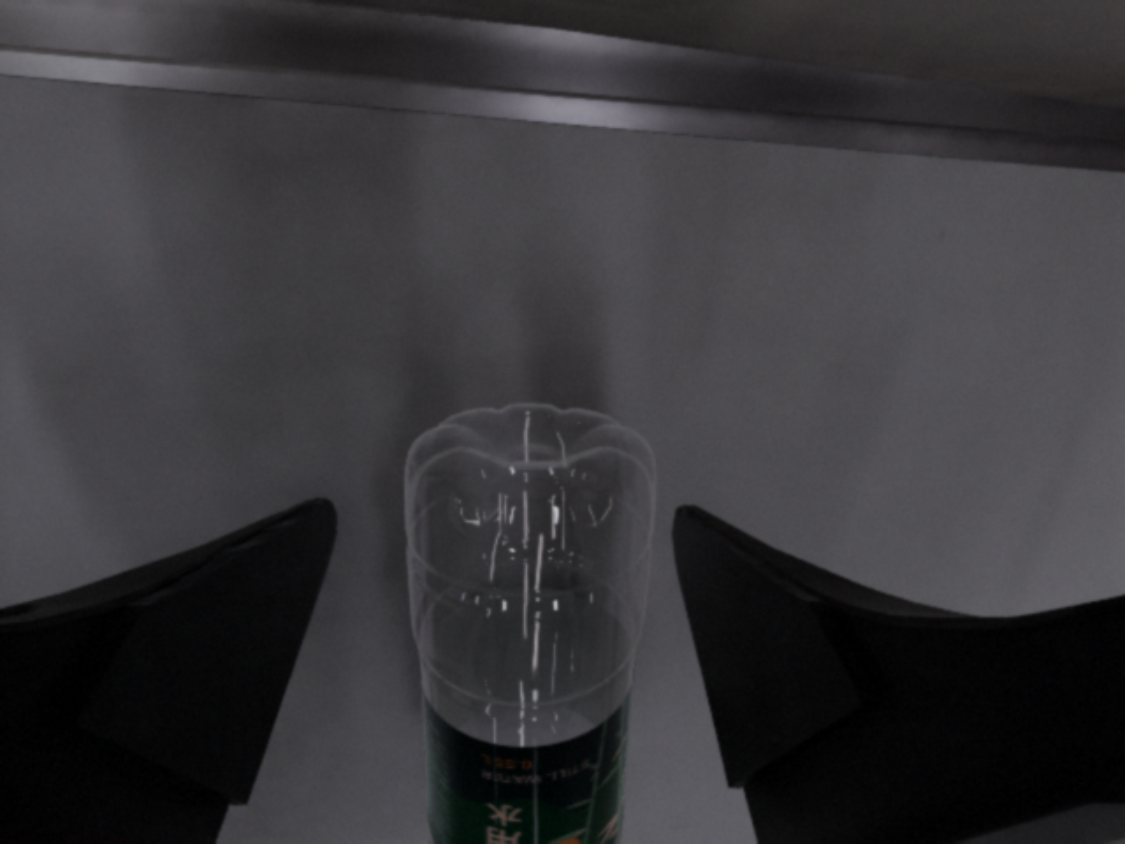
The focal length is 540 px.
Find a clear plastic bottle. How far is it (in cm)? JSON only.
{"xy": [540, 537], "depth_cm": 11.1}
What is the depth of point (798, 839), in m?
0.090
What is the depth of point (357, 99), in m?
0.145
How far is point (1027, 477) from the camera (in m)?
0.221
